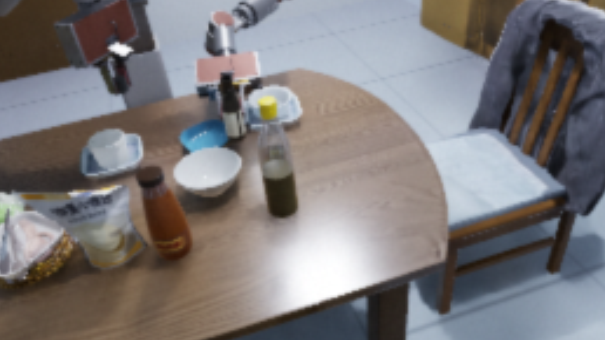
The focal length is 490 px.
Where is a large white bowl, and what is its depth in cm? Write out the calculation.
Position in the image: (202, 174)
Opposite edges: (173, 172), (238, 172)
Size in the image = 238 - 173 = 65 px
True size ≈ 14.0 cm
Distance = focal length × true size / size in the image = 490 × 14.0 / 65 = 105.5 cm
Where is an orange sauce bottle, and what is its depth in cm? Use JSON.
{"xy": [174, 226], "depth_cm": 86.9}
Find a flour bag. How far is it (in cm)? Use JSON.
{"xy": [90, 209], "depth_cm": 85.1}
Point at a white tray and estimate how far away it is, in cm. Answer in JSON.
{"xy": [15, 252], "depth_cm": 92.8}
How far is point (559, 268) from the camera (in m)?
1.654
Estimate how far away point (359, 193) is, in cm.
101.1
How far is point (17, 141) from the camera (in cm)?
133.8
